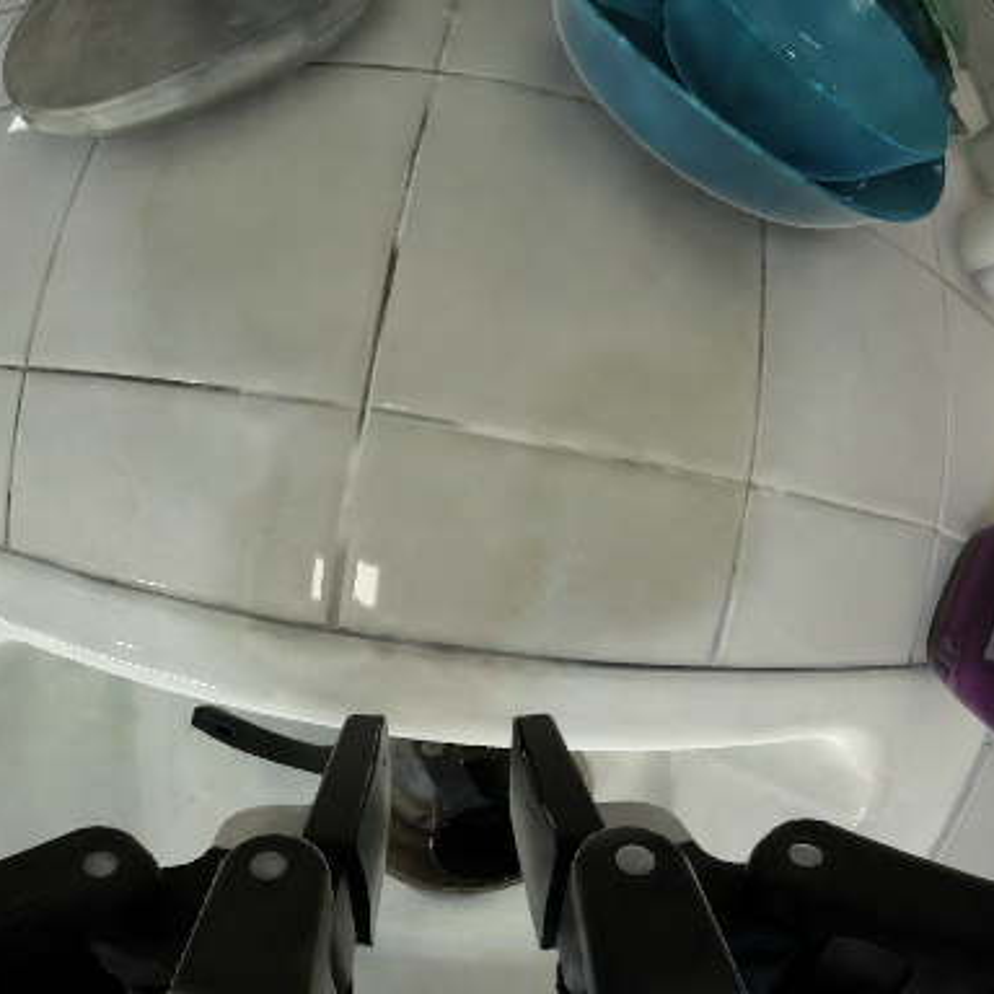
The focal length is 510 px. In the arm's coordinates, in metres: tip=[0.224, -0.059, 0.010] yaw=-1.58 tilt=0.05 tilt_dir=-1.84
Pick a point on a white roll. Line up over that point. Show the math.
White roll: pixel (966, 254)
Where the gripper would land: (438, 675)
Error right in the picture ≈ 0.246 m
Error up in the picture ≈ 0.158 m
Picture right, in the arm's axes = (cos(yaw), sin(yaw)) = (cos(-1.58), sin(-1.58)) = (-0.009, -1.000)
Picture up, in the arm's axes = (-sin(yaw), cos(yaw)) = (1.000, -0.009)
Move = error right · picture right + error up · picture up = 0.246 · (-0.009, -1.000) + 0.158 · (1.000, -0.009) = (0.156, -0.247) m
Target = tip + move = (0.224, -0.059) + (0.156, -0.247) = (0.380, -0.306) m
Distance to move = √(0.156² + (-0.247)²) = 0.292 m
Already lined up (within 0.02 m)? 0.292 ≥ 0.02, so no
